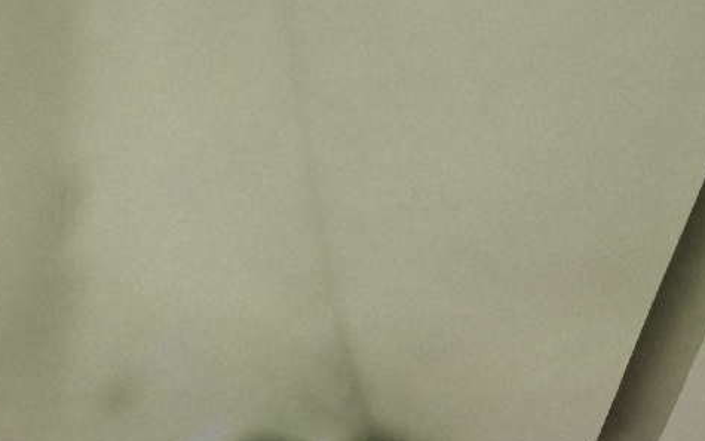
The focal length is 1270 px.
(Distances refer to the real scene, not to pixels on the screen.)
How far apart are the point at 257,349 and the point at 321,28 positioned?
36mm

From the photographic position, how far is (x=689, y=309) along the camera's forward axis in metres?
0.146

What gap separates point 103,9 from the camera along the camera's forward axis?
0.123 metres

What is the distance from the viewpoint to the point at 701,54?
0.416 ft

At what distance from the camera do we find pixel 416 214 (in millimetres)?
138

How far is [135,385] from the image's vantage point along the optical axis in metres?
0.137

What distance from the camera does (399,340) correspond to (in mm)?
147

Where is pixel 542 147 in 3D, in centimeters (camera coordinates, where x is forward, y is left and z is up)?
(13.2, -2.0, 0.8)

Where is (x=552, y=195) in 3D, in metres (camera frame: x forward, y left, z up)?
(0.134, -0.021, 0.003)

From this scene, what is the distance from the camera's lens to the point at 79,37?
0.404 ft

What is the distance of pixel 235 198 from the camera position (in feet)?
0.443

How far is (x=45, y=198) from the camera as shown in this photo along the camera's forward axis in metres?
0.127

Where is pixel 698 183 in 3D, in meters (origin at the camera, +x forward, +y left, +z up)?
(0.133, -0.036, 0.004)
